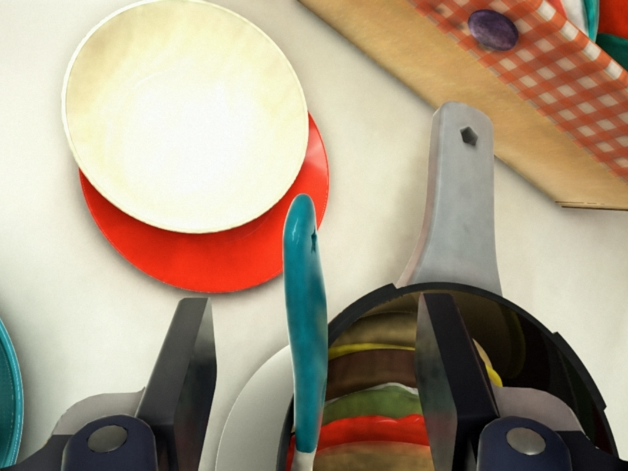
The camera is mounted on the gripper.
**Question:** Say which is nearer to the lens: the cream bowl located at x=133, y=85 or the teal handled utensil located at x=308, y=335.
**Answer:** teal handled utensil

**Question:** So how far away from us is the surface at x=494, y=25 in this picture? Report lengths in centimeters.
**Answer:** 21.6

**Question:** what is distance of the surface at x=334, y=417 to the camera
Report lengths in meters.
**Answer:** 0.192

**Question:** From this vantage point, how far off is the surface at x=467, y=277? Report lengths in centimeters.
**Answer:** 20.1

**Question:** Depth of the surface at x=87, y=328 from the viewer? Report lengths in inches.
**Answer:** 8.7

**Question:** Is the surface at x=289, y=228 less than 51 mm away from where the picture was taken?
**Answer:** No

